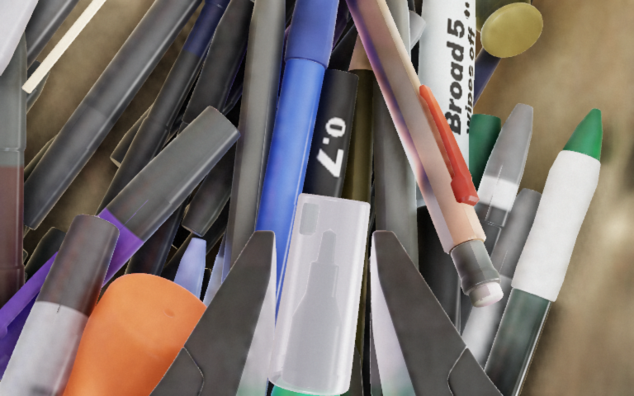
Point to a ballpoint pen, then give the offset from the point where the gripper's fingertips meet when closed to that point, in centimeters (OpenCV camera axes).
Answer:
(562, 200), offset (5.4, -1.0, 1.5)

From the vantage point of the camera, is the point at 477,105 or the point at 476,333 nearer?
the point at 476,333

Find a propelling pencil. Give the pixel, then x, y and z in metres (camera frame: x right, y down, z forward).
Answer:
[456,214], at (0.028, 0.003, 0.145)

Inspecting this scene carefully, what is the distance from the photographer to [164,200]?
15.8 cm

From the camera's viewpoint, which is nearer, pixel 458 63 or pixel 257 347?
pixel 257 347

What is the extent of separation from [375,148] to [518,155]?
34 mm

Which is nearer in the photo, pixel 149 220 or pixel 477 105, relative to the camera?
pixel 149 220

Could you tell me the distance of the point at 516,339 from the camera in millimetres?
161

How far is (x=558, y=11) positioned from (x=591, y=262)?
8.3 cm

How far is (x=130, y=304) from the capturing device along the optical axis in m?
0.138

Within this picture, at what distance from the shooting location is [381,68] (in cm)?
16.4

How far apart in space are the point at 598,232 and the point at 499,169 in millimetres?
26

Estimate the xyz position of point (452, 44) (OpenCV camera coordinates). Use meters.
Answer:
(0.035, -0.040, 0.185)

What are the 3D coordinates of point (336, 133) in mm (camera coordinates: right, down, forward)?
(5, -15, 171)

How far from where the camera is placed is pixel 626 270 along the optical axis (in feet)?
0.496

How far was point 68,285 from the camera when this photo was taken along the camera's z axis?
140 mm

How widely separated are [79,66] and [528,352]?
0.136 meters

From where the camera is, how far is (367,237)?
0.176m

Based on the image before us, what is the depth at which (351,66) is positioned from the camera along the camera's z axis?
17.9 cm
